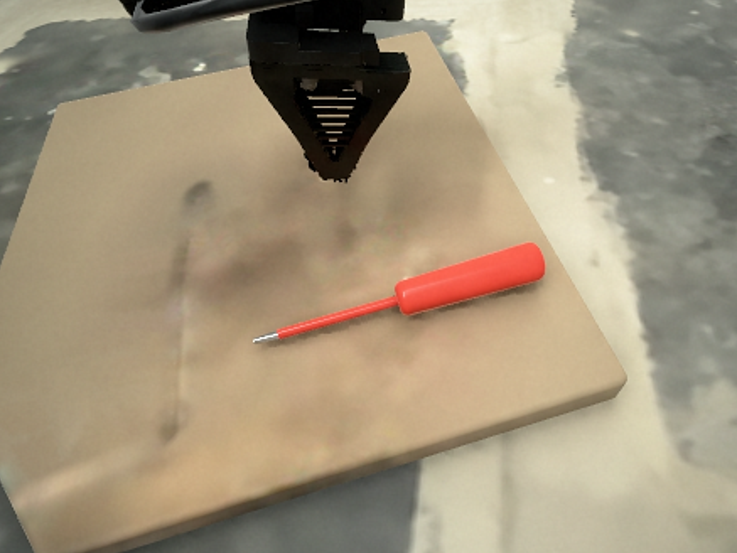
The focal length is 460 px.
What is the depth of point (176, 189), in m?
0.359
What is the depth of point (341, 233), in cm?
32.1
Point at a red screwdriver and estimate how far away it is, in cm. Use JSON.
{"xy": [532, 263], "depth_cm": 26.9}
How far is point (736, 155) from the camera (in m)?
0.379
